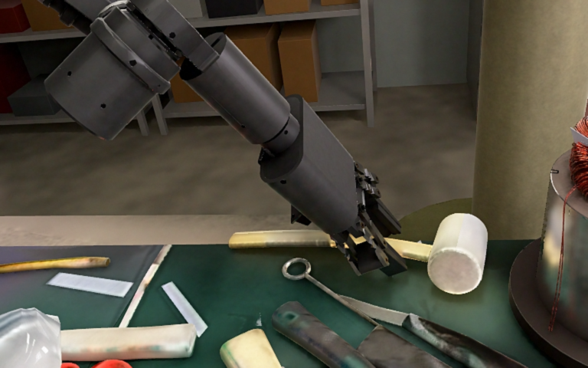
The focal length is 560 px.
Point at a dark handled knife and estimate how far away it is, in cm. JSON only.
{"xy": [472, 347], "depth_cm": 50.5}
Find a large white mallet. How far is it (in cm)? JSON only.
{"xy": [457, 258], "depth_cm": 54.0}
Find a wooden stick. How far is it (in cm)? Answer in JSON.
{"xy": [59, 263], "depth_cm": 69.4}
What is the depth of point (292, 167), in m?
0.446
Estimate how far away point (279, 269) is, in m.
0.645
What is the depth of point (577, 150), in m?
0.452
